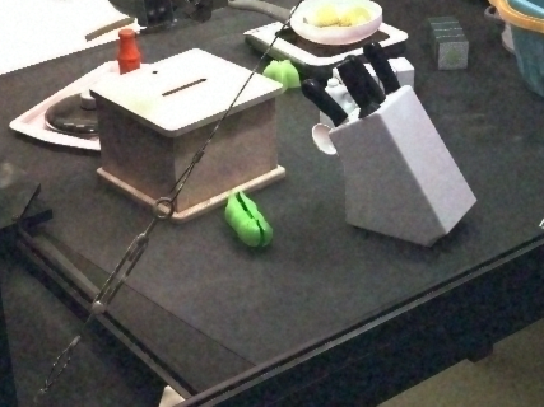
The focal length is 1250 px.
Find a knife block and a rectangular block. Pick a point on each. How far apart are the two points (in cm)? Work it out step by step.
Knife block: at (398, 196), depth ≈ 119.0 cm
Rectangular block: at (446, 55), depth ≈ 155.7 cm
Difference across the image ≈ 20.6 cm
Depth difference = 155.7 − 119.0 = 36.7 cm
Total distance = √(difference across the image² + depth difference²) = √(20.6² + 36.7²) = 42.1 cm
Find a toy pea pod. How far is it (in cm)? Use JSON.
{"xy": [237, 215], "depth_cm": 123.9}
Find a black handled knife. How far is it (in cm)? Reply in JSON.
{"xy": [376, 55], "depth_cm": 120.8}
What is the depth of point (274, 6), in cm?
162.2
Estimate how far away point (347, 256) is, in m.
1.20
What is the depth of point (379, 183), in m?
1.20
